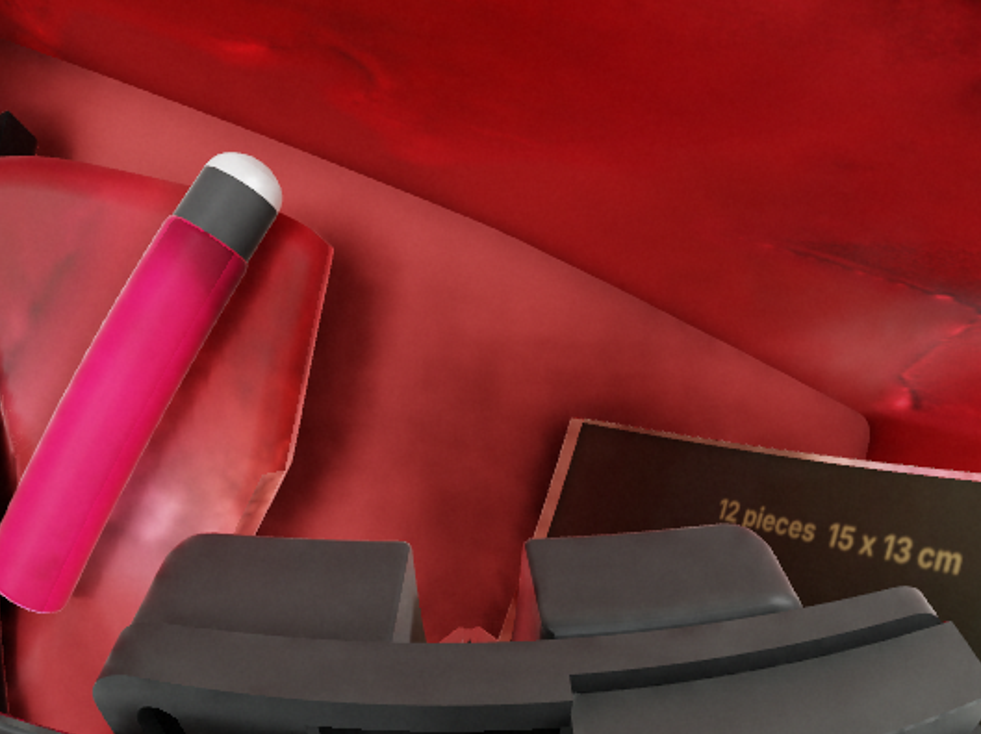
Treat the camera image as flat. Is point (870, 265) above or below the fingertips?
above
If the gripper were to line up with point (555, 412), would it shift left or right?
right
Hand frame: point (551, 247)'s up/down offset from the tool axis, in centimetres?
up by 7.8 centimetres
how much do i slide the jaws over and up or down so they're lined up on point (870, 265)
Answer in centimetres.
right by 8.5 centimetres; up by 9.1 centimetres
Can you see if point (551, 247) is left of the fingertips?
no
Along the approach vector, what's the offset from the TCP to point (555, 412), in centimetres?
5.3 centimetres
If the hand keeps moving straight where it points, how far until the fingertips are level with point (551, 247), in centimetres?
6.8 centimetres
